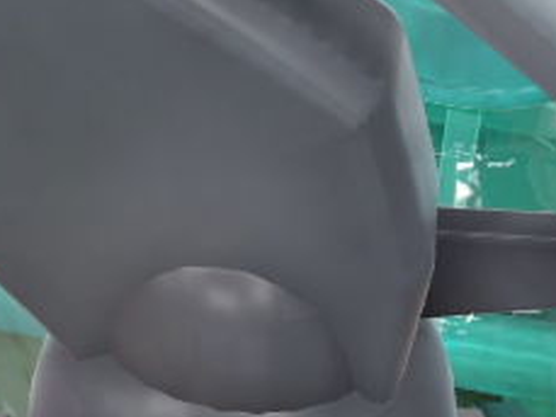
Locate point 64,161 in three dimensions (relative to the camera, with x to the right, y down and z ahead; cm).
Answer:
(-1.0, -0.2, 5.0)

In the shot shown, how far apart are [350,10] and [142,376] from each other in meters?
0.021

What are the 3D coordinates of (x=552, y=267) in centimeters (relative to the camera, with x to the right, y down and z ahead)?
(1.4, 0.3, 5.5)

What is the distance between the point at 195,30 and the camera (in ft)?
0.149

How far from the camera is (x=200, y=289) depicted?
0.169ft

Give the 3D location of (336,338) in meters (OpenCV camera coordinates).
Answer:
(0.003, 0.006, 0.053)

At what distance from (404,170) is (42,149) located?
0.055ft

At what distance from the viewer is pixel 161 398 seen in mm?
53

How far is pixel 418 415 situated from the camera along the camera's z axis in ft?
0.186

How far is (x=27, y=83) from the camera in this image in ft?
0.157

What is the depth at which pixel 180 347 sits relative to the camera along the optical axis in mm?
52

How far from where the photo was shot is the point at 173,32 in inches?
1.79

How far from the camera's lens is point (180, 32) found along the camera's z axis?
1.79 inches

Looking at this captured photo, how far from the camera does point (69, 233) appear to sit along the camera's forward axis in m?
0.052
